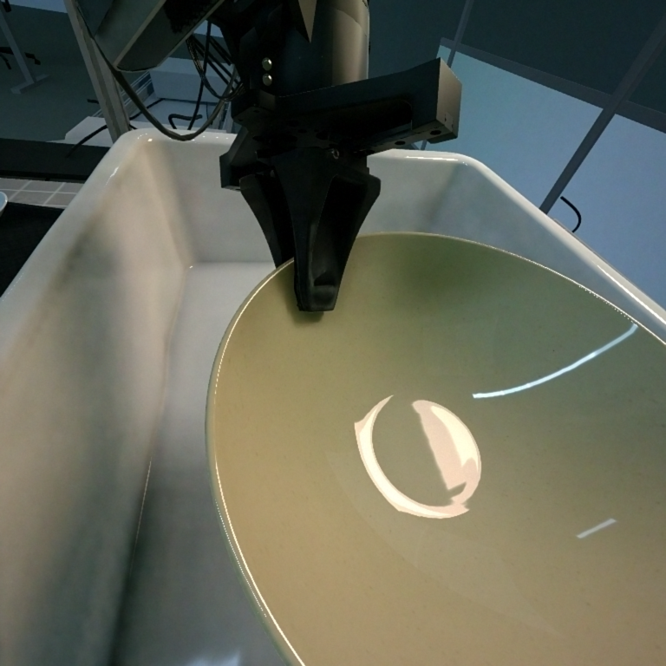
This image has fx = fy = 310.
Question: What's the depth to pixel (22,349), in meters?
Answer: Roughly 0.130 m.

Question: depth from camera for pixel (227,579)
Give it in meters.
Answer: The camera is 0.197 m from pixel (227,579).

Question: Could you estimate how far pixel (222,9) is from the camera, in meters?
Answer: Looks like 0.130 m.

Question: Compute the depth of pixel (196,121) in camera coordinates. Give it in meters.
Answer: Close to 0.906 m.

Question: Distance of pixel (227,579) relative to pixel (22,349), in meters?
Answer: 0.177 m

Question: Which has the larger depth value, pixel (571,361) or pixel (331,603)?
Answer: The farther one is pixel (571,361).

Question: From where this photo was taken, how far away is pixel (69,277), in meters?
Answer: Roughly 0.165 m.

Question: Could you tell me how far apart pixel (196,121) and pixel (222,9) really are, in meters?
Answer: Roughly 0.980 m in a straight line.

